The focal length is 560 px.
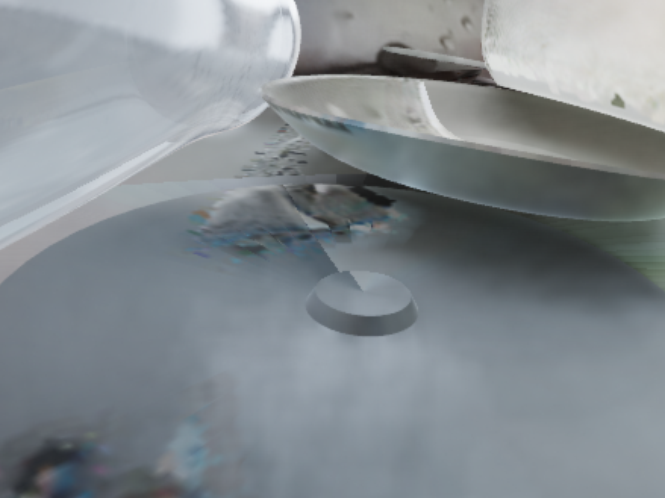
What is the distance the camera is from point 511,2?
114 millimetres

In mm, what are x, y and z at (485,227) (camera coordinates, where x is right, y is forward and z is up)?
(23, 82, 3)

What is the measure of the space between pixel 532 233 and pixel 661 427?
4.2 centimetres

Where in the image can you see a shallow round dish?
[580,180]

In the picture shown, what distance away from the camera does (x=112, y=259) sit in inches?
2.55

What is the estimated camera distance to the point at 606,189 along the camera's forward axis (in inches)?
2.52

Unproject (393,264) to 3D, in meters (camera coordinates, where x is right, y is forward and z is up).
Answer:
(0.007, 0.069, -0.002)

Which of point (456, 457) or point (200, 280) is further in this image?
point (200, 280)

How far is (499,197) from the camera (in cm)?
7.0

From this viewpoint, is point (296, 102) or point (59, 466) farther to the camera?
point (296, 102)

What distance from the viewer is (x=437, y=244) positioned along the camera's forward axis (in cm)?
7.6

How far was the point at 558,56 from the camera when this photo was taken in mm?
103

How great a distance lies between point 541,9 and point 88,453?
0.113 metres

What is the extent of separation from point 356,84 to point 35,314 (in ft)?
0.336

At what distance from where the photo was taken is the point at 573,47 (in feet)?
0.324

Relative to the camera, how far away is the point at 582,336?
55 millimetres

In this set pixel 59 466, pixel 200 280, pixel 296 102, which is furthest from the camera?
pixel 296 102

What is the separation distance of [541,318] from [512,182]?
0.017 m
